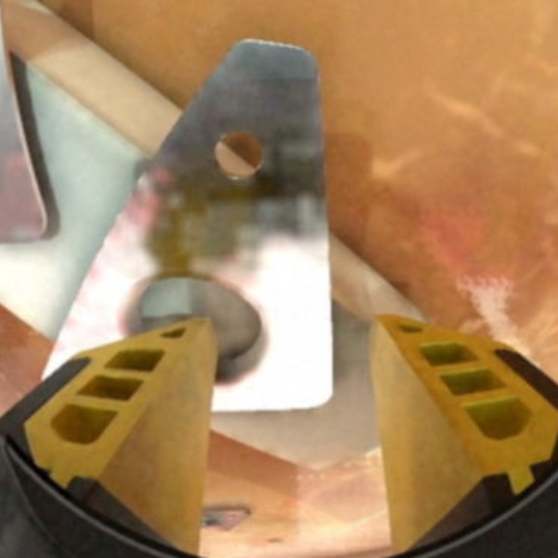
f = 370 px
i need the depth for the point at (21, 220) Roughly 7.6 cm.
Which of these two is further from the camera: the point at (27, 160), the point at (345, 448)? The point at (345, 448).
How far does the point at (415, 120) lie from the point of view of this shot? Roughly 10.4 cm.
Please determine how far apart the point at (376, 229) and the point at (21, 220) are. Roughly 11.2 cm.
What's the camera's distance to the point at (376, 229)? Roughly 12.9 cm.
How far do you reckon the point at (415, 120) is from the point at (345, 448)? Roughly 13.4 cm.
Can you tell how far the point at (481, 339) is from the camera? Roughly 7.4 cm.
